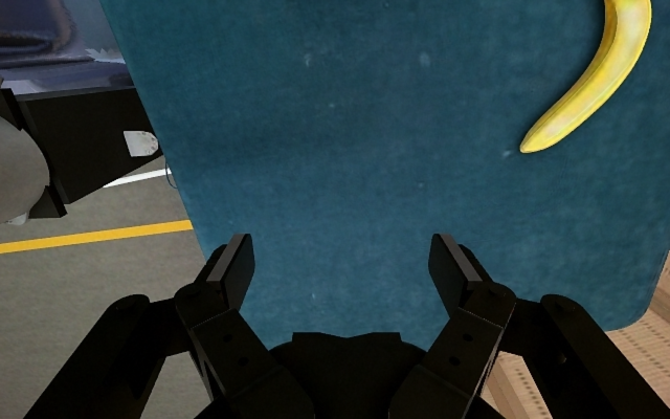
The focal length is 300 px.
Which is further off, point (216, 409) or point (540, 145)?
point (540, 145)
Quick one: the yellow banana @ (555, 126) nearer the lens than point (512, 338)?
no
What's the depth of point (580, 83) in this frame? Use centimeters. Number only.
34.9
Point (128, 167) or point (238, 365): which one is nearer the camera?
point (238, 365)
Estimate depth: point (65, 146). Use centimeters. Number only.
43.1
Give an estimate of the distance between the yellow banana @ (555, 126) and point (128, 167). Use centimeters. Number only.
67.0
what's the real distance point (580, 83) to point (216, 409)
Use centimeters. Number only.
45.8
